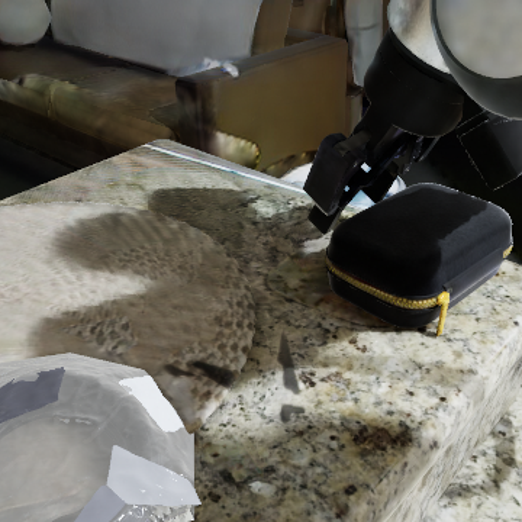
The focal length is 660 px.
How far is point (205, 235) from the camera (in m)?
0.589
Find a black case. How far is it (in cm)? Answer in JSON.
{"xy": [396, 273], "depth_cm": 45.6}
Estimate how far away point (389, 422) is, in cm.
40.7
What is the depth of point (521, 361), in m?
0.551
